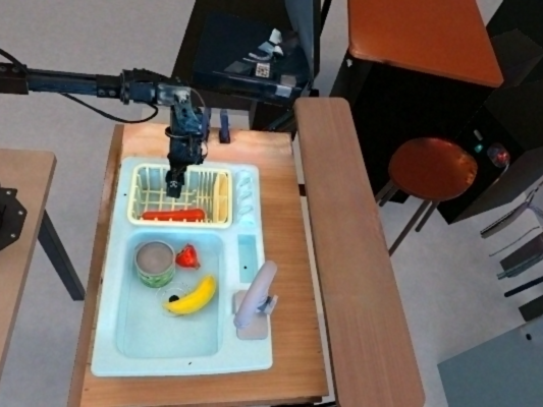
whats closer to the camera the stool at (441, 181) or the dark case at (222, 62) the dark case
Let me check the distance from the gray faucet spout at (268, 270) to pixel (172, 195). 252 mm
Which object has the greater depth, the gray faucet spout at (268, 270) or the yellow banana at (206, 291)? the yellow banana
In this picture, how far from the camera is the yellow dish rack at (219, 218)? 794 mm
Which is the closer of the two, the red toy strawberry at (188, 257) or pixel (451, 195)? the red toy strawberry at (188, 257)
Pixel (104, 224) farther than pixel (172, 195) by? 123 mm
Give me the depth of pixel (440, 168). 1475 mm
